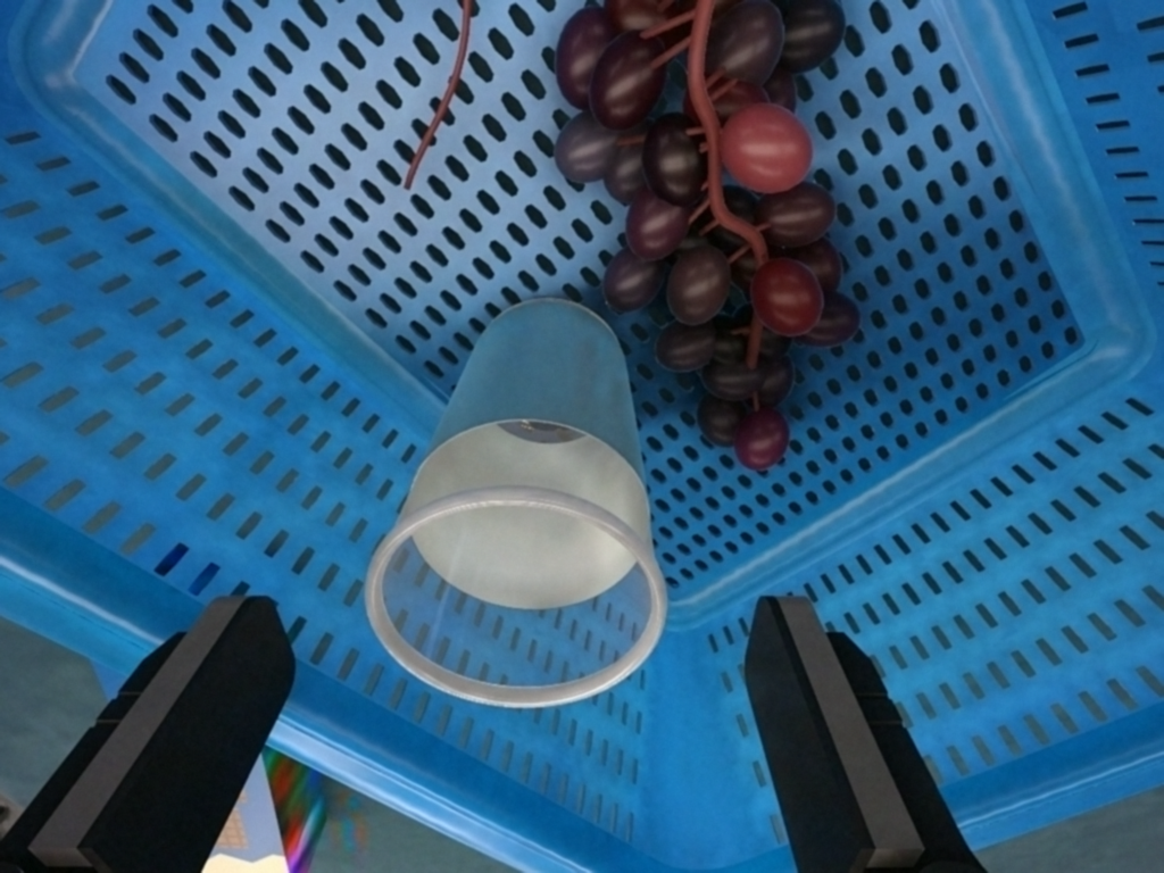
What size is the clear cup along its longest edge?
about 86 mm
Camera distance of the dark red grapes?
about 135 mm
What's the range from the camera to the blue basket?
about 170 mm
